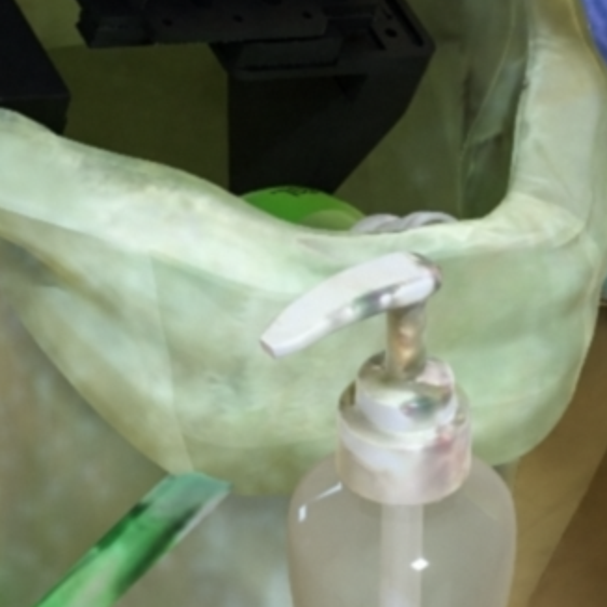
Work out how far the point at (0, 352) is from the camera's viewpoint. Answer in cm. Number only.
103.8
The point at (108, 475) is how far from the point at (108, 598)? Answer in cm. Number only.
4.3
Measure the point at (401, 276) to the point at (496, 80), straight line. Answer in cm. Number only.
20.3
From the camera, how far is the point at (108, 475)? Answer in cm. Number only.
103.4
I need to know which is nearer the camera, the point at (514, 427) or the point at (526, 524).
point at (514, 427)
